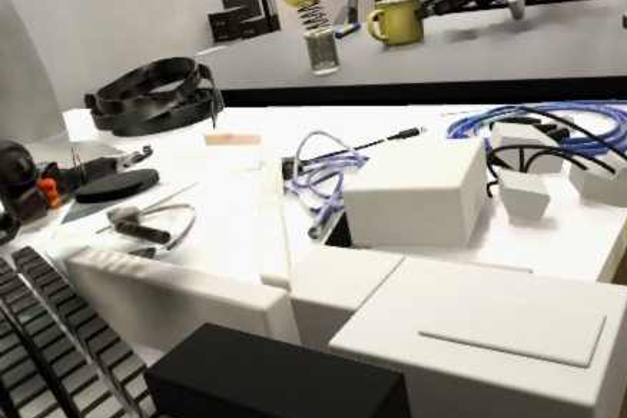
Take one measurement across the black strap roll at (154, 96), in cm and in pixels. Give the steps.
Physical size ≈ 20.2 cm
Edges: (96, 102), (220, 91)
Size in the image = sqrt((220 - 96)^2 + (102 - 91)^2) = 124 px
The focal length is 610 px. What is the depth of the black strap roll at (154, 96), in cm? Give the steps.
Distance = focal length * physical size / size in the image = 610 * 20.2 / 124 = 99.4 cm
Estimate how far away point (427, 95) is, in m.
0.902
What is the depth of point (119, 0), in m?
2.389
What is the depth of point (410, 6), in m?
1.195
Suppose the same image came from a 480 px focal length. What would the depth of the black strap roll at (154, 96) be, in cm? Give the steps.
Distance = focal length * physical size / size in the image = 480 * 20.2 / 124 = 78.2 cm
